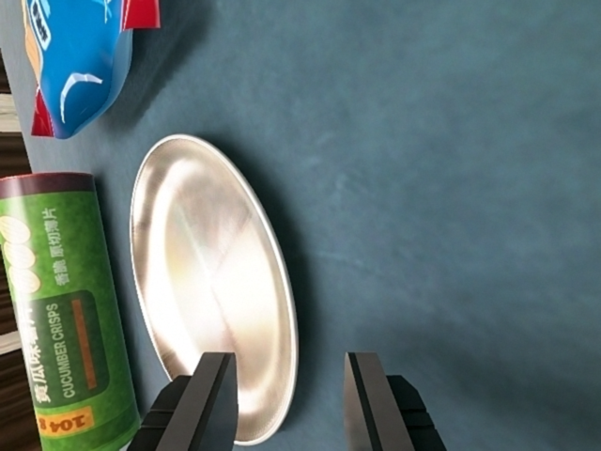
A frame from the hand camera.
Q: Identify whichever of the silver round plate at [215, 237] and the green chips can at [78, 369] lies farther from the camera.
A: The green chips can is further away.
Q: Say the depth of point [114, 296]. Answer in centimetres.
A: Roughly 28.4 centimetres from the viewpoint.
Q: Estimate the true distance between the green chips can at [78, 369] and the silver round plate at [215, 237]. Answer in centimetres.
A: Somewhere around 17.3 centimetres.
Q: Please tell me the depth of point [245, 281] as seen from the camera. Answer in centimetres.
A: About 15.3 centimetres from the camera.
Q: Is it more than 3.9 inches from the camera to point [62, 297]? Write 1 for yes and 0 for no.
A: 1
